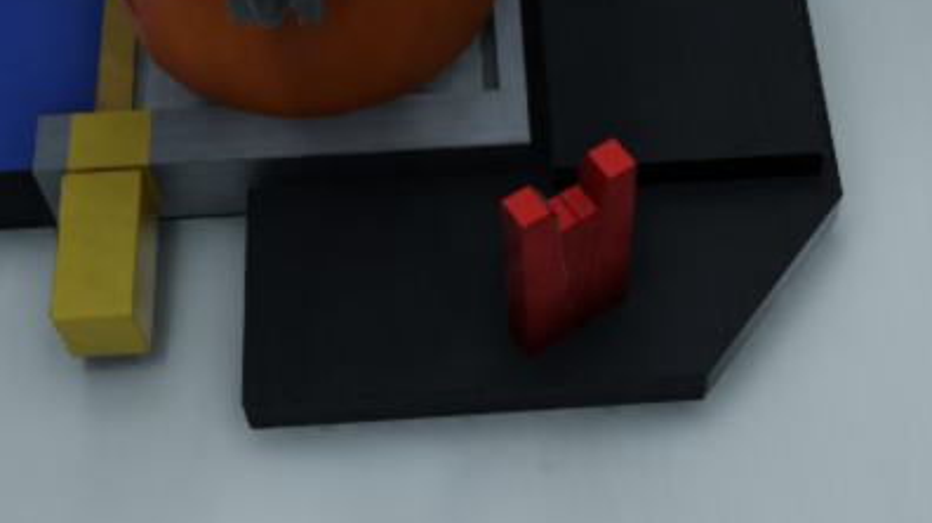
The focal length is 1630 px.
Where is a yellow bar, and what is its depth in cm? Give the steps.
Pixel: (92, 283)
Edge pixels: (98, 355), (109, 172)
Apparent size = √((109 − 98)² + (355 − 172)²) = 183 px
Physical size ≈ 3.7 cm
Depth = focal length × physical size ÷ apparent size = 1630 × 3.7 ÷ 183 = 33.0 cm
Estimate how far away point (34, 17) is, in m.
0.36
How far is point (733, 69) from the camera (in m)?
0.34
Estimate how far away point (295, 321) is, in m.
0.32
